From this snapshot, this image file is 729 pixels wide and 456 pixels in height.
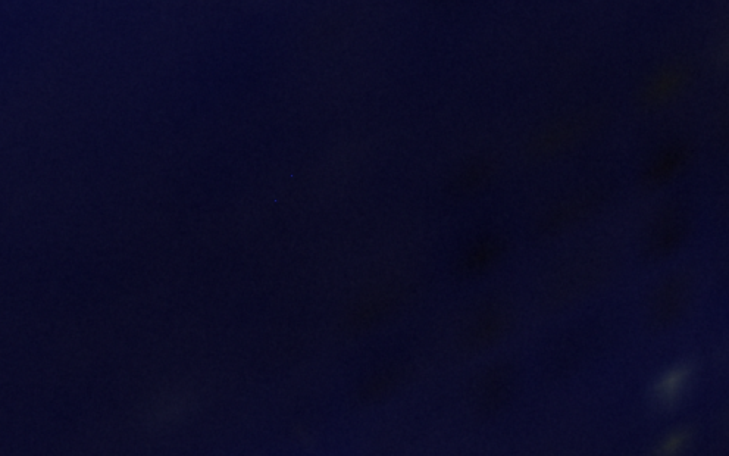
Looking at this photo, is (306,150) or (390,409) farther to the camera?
(390,409)

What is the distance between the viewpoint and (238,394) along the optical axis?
560 millimetres

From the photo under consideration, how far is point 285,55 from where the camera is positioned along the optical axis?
1.655 feet

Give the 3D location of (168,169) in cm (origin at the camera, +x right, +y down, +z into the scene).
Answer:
(-3.7, -1.1, 50.7)

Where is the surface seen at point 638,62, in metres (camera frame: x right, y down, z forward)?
(0.058, -0.035, 0.559)

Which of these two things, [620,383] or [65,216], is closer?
[65,216]

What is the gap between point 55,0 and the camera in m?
0.467

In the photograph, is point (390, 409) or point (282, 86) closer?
point (282, 86)

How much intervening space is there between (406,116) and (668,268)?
104mm

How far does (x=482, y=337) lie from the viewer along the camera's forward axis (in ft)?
1.938

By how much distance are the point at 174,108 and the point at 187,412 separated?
0.083 metres

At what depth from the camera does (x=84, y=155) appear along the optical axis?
49.4 cm

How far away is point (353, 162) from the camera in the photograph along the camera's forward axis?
1.748 ft

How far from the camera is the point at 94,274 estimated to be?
0.515m

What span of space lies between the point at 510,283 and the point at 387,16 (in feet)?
0.306

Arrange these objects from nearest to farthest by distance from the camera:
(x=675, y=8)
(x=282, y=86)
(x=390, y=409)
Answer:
(x=282, y=86) < (x=675, y=8) < (x=390, y=409)

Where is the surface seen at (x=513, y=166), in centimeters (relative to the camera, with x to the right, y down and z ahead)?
(3.1, -1.3, 55.9)

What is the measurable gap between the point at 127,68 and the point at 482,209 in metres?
0.106

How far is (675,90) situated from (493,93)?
50mm

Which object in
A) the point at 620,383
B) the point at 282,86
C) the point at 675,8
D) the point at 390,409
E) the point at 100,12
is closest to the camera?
the point at 100,12

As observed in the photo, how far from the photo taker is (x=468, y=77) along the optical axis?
1.753 feet

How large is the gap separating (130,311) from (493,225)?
0.283 feet

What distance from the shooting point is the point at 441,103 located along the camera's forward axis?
0.535 metres
